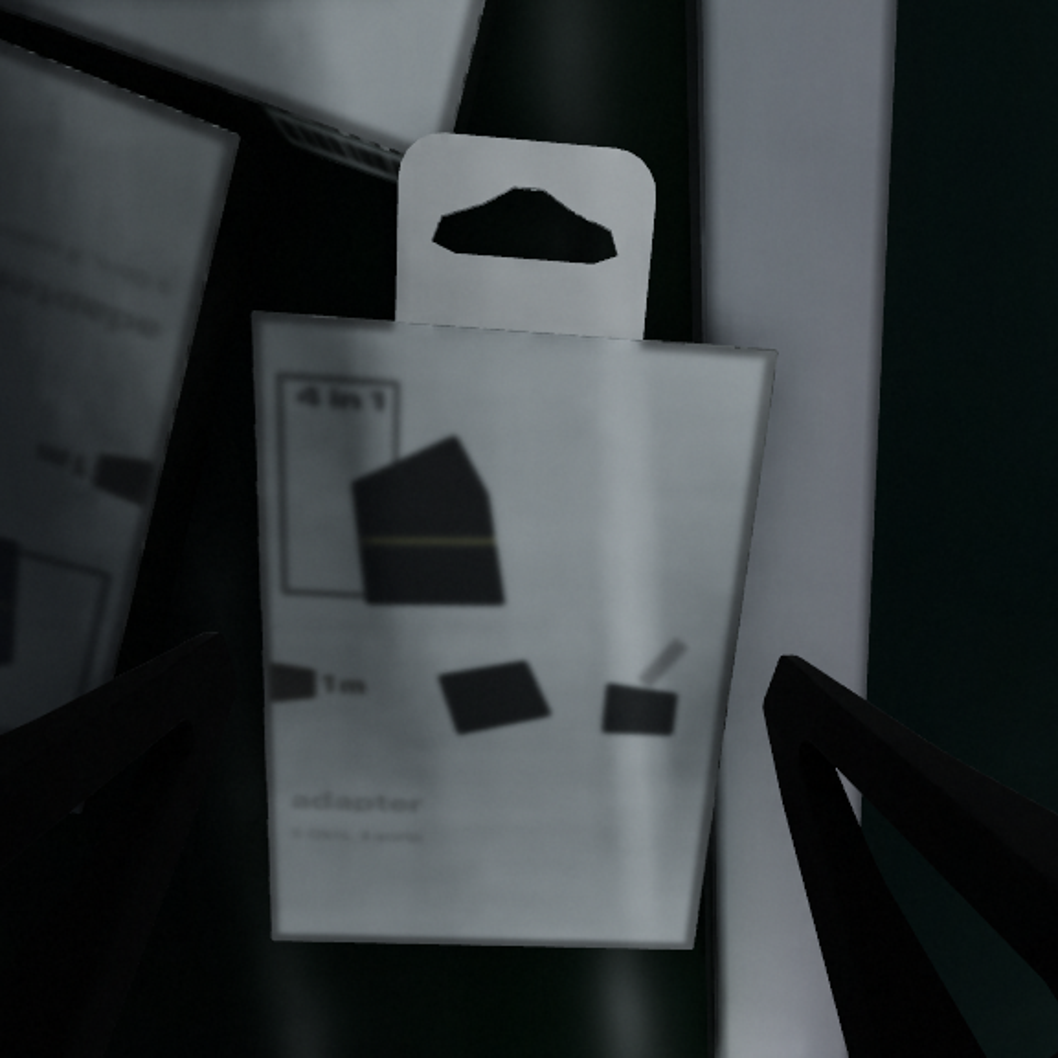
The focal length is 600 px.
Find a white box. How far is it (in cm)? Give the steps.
Pixel: (515, 550)
Opposite edges: (501, 945), (519, 139)
Size in the image = √((519 - 501)² + (945 - 139)²) = 806 px
Actual size ≈ 16.1 cm
Depth = focal length × actual size / size in the image = 600 × 16.1 / 806 = 12.0 cm
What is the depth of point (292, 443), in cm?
11.0
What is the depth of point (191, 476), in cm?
12.3
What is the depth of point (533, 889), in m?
0.132
